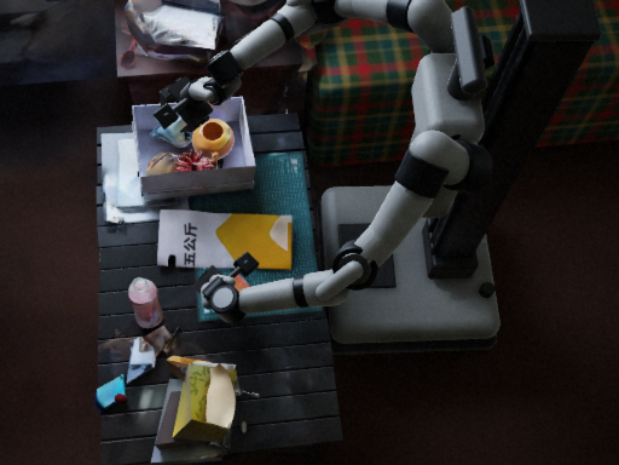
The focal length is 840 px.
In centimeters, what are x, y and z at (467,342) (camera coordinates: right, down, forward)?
(44.6, 30.9, 236.9)

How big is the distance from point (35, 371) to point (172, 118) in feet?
3.119

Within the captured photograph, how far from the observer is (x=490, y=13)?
2465 mm

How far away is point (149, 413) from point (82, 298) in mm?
706

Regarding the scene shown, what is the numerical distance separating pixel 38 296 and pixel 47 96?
2.317 ft

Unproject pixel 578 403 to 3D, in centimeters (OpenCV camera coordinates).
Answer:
(77.5, 49.3, 241.8)

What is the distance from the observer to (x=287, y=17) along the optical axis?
1.816m

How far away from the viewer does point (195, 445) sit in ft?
5.972

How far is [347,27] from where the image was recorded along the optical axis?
2.413 metres

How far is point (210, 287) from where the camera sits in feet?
5.762

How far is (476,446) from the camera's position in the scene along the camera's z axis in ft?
7.704

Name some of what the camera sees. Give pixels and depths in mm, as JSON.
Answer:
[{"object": "shiny silver package", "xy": [207, 30], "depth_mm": 2198}, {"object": "pink bottle", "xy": [143, 300], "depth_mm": 1809}, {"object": "yellow package", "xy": [210, 389], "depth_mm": 1733}, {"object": "small white packet", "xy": [146, 359], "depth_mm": 1907}, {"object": "flat grey slab", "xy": [189, 455], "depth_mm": 1809}]

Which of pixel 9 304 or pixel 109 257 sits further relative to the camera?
pixel 9 304

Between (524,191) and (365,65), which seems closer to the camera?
(365,65)

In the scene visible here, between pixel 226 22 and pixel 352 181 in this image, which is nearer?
pixel 226 22

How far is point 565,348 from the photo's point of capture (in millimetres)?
2489

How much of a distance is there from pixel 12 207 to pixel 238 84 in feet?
3.693

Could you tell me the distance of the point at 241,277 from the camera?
1.992 metres
